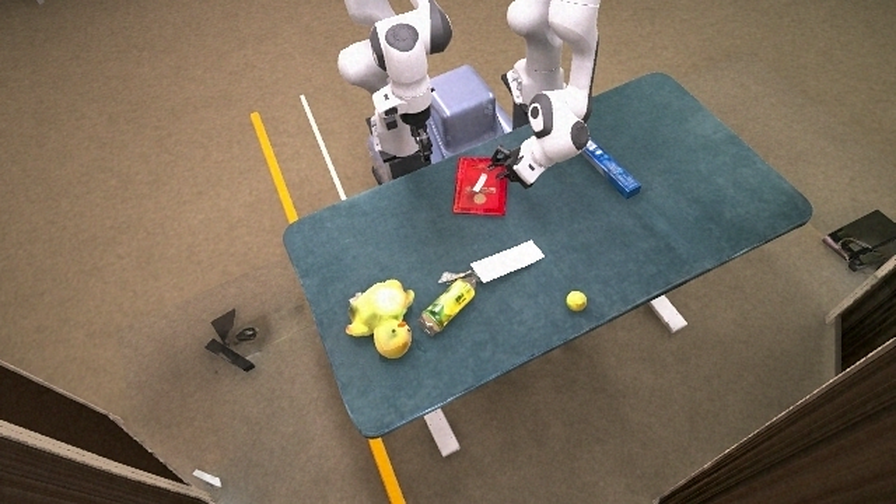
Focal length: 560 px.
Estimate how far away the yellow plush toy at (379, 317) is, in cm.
144.6
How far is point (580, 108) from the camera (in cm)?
141.3
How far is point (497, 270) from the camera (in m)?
1.508
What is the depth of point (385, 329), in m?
1.386
